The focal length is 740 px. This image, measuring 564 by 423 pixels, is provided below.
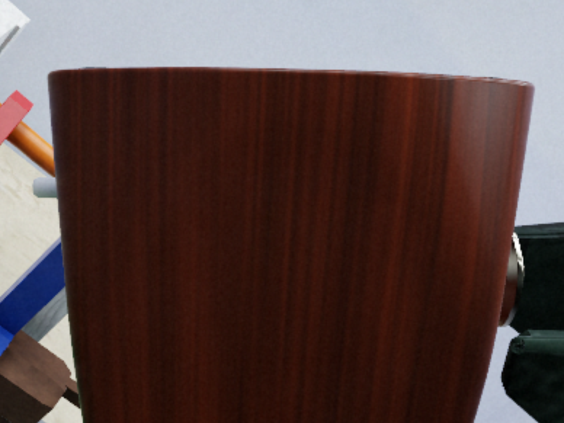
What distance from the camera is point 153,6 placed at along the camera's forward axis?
25.64 inches

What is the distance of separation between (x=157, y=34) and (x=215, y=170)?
57.2cm

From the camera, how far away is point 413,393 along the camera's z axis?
13.4 cm

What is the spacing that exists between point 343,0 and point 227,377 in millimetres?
576

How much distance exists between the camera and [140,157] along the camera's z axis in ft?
0.389

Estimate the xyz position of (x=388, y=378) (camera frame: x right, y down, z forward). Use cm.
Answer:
(1.9, 3.0, 13.3)

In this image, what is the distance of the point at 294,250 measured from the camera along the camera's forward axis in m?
0.125

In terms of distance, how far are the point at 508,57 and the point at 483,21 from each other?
4.3cm

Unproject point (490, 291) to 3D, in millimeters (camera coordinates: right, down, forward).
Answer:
(36, 14, 129)

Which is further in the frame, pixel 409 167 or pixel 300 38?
pixel 300 38

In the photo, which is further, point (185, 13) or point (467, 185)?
point (185, 13)

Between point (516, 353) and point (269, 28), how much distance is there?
1.864 ft

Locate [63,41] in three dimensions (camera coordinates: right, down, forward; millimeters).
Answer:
(-196, -152, 657)

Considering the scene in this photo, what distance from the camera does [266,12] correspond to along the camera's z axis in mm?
662

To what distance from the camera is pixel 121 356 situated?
0.419ft

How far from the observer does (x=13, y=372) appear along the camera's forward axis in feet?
1.049

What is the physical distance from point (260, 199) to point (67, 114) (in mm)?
36

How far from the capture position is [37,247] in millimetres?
609

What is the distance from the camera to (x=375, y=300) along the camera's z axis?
128mm

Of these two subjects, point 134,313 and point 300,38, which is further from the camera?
point 300,38

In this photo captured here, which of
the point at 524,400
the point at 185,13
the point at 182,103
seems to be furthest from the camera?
the point at 185,13

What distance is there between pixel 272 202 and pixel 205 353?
30 millimetres

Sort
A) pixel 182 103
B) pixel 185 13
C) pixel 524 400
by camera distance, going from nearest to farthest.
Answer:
pixel 182 103 → pixel 524 400 → pixel 185 13
